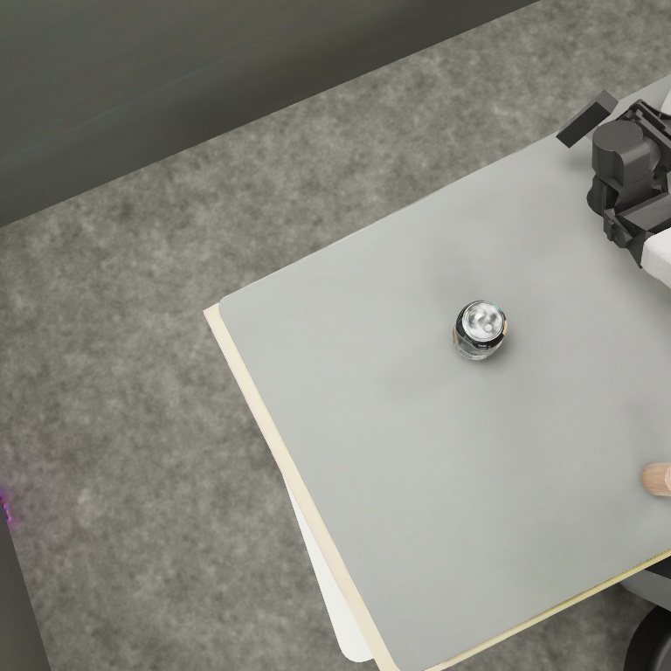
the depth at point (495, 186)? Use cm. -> Around 110.3 cm
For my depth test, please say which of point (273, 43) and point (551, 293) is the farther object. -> Point (273, 43)
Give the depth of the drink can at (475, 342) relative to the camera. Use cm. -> Around 95.2 cm
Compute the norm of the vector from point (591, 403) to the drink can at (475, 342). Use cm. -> Around 21.3 cm
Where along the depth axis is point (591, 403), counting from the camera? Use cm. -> Around 102.7 cm
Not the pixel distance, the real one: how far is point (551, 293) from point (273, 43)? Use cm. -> Around 103.3 cm
